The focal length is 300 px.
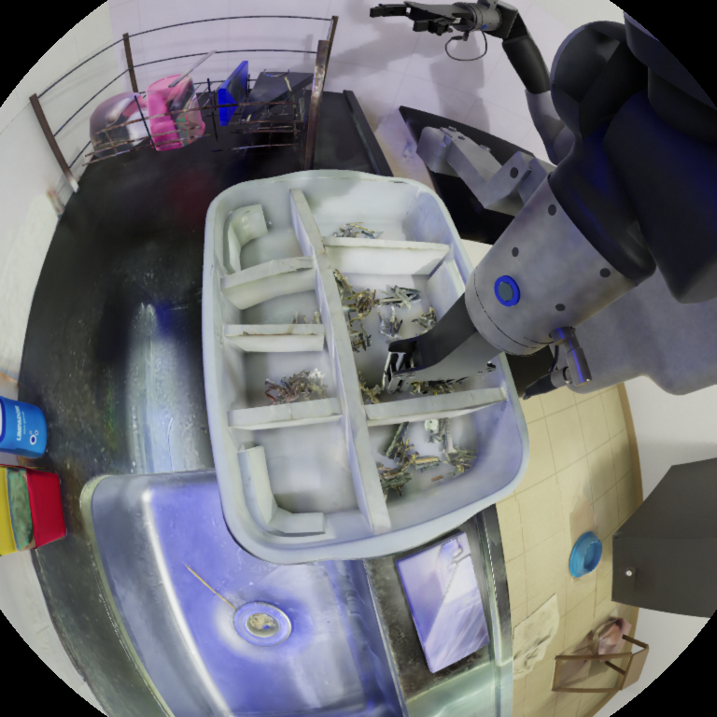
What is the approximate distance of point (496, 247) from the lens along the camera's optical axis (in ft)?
0.39

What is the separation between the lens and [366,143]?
43.9 cm

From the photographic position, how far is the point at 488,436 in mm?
282

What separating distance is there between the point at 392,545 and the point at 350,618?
0.911ft

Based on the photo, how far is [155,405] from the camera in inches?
9.92

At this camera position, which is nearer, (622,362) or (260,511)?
(260,511)

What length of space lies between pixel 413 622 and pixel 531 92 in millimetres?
847

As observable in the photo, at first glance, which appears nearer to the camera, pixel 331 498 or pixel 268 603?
pixel 331 498

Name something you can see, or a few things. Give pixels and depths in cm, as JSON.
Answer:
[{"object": "dish rack", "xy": [310, 148], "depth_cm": 34.1}, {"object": "white divided tub", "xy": [283, 480], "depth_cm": 25.5}, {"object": "flat rectangular panel", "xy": [437, 566], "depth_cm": 25.2}, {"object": "red sponge holder", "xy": [42, 488], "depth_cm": 16.1}, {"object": "floor cloth", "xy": [530, 634], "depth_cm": 100.3}]

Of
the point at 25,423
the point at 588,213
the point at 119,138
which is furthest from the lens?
the point at 119,138

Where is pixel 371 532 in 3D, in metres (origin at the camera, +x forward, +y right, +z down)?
(0.206, 0.010, 0.134)

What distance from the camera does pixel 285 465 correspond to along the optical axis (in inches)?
10.23

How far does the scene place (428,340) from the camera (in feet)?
0.67

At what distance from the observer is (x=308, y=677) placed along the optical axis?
0.28 meters

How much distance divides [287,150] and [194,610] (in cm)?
73.1

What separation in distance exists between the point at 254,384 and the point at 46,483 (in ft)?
0.88

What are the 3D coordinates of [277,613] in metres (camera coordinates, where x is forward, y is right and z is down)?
(0.320, -0.119, 0.375)

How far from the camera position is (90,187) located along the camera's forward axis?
0.31m
